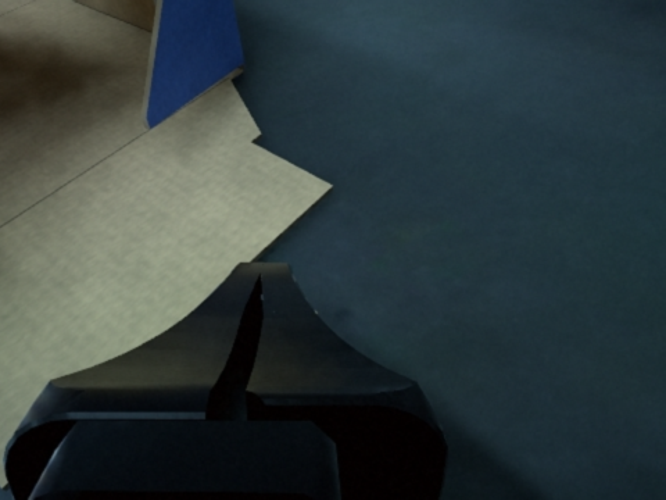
the spot at pixel column 240, row 397/the spot at pixel column 582, row 196 closer to camera:
The spot at pixel column 240, row 397.
distant one of the spot at pixel column 393, row 18, the spot at pixel column 292, row 95:
The spot at pixel column 393, row 18.
depth reading for the spot at pixel column 200, row 354:
3.0 inches.
depth at the spot at pixel column 477, row 156:
8.5 inches.
measured depth of the spot at pixel column 250, row 268:
4.7 inches.
the spot at pixel column 477, row 156 distance from the spot at pixel column 200, row 354:
6.7 inches.
